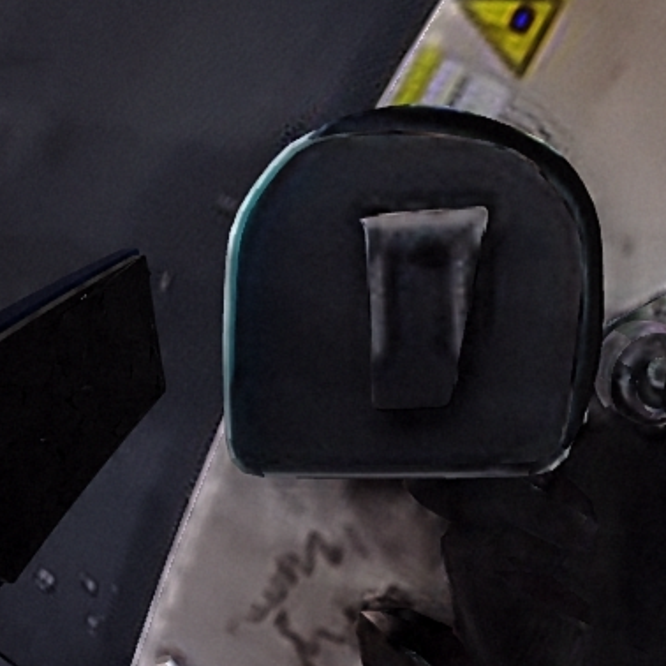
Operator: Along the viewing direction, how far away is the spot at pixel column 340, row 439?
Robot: 10.2 cm
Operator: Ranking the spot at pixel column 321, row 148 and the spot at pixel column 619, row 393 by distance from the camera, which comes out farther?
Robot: The spot at pixel column 619, row 393
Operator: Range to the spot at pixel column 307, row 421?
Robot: 10.2 cm
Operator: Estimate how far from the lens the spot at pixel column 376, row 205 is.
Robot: 9.9 cm
